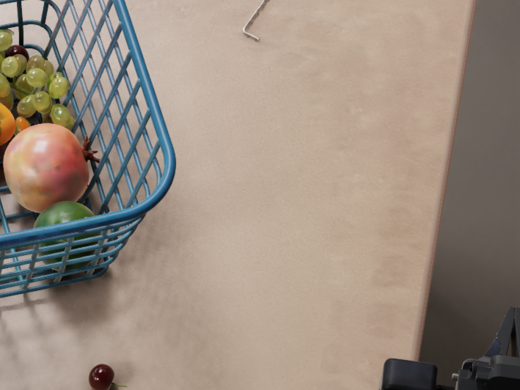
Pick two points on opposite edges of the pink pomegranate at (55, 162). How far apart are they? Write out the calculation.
Actual size ~ 7.7 cm
Edges: (6, 179), (91, 151)
Size in the image = sqrt((91 - 6)**2 + (179 - 151)**2) = 89 px
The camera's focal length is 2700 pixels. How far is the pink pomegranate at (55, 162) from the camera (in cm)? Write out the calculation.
Distance from the camera = focal length * actual size / size in the image = 2700 * 7.7 / 89 = 233.6 cm
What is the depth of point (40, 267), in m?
2.220
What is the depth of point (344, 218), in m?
2.348
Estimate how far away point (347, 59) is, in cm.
245.4
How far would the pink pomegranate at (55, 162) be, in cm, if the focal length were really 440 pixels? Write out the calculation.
Distance from the camera = focal length * actual size / size in the image = 440 * 7.7 / 89 = 38.1 cm
